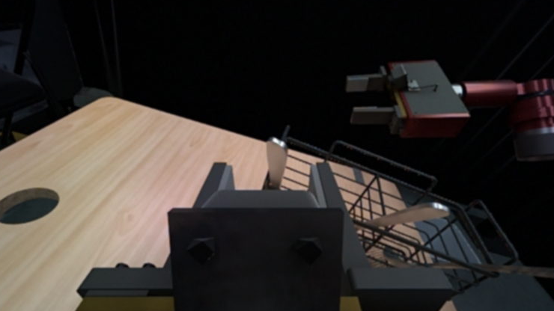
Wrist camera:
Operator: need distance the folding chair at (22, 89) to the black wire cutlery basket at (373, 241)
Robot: approximately 110.4 cm
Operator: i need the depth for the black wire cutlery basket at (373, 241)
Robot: approximately 19.7 cm
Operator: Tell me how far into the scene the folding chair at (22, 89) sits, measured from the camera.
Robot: approximately 75.8 cm
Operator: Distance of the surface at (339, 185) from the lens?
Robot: approximately 43.2 cm
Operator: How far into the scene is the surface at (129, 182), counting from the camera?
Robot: approximately 30.4 cm
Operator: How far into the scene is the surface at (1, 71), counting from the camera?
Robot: approximately 78.4 cm
